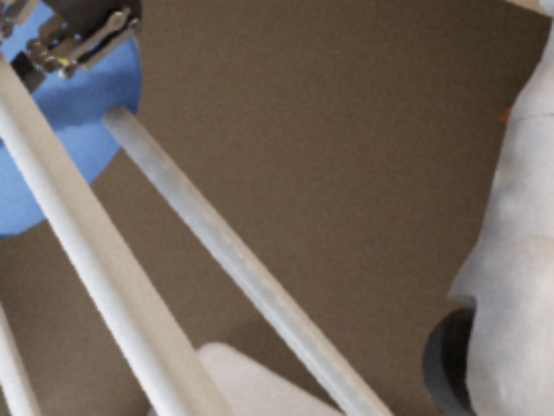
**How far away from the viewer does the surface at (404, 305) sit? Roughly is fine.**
199 cm.

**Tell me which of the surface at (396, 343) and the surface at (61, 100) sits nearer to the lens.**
The surface at (61, 100).

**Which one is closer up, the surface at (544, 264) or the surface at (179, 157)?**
The surface at (544, 264).

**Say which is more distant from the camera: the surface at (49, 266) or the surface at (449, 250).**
The surface at (449, 250).

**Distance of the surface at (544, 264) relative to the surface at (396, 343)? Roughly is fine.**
146 cm.

